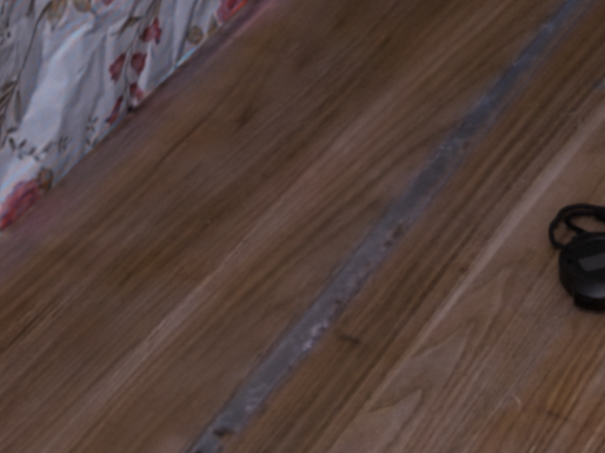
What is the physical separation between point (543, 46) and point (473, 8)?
82 mm

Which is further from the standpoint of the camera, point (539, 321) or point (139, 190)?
point (139, 190)

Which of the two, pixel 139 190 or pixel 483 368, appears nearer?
pixel 483 368

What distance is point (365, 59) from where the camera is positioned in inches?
63.92

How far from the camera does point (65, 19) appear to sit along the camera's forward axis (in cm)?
151.9

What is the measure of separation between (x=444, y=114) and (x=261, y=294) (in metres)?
0.235

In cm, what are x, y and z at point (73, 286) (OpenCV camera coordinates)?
(-16.8, 4.4, 146.1)

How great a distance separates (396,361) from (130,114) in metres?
0.371

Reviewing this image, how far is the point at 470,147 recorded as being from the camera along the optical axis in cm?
152.1

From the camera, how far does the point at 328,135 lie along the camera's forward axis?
5.100ft

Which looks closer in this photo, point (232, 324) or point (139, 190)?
point (232, 324)

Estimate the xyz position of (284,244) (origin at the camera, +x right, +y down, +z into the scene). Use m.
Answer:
(-0.013, 0.013, 1.465)

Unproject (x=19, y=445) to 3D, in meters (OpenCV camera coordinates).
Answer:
(-0.191, 0.148, 1.348)

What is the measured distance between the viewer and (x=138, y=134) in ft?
5.206

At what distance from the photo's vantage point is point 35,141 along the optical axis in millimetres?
1526

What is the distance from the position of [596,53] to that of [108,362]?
1.583 feet

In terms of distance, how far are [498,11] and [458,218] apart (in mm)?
262

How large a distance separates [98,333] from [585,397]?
1.157 ft

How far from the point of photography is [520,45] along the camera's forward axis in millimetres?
1611

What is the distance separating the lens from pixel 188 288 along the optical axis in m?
1.442

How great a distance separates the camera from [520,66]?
1.589 metres
